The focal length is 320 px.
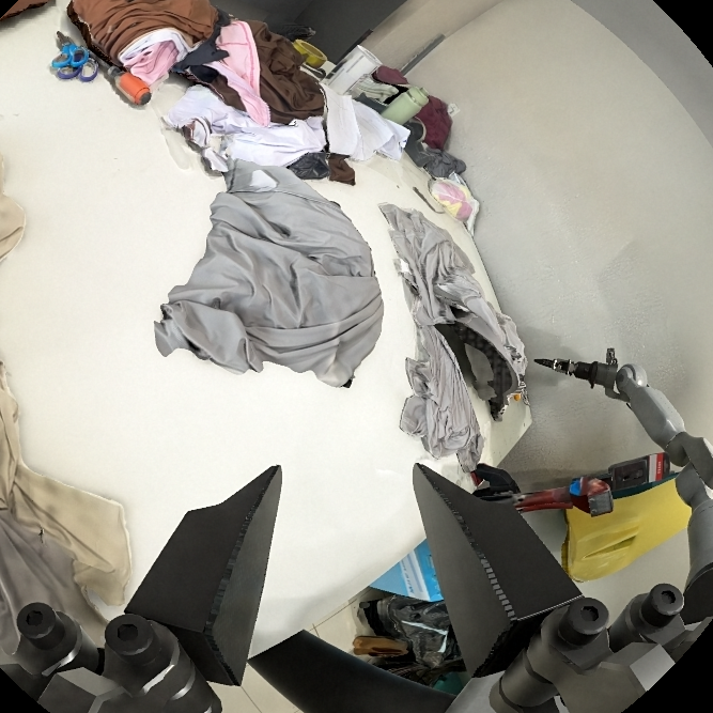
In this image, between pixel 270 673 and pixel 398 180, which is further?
pixel 398 180

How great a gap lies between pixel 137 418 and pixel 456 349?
2.063ft

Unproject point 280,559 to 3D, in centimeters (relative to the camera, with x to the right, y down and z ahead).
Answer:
(-7.9, 22.3, 29.7)

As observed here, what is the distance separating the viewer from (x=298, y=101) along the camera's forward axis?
18.51 inches

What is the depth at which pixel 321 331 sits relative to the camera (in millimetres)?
380

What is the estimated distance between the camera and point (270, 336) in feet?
1.155

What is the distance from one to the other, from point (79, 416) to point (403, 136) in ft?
3.267

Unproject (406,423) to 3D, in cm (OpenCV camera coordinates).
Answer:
(7.9, 10.5, 49.4)

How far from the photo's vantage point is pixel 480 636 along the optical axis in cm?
3.4

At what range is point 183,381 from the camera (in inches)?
11.25

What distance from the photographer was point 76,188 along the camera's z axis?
22.8 cm

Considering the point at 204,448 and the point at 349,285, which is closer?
the point at 204,448

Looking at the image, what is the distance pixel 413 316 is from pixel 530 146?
870mm

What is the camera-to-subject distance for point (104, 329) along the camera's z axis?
238 mm

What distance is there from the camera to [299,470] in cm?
35.0

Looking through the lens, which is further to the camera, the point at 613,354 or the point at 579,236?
the point at 579,236

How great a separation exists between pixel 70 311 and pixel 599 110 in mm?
1417

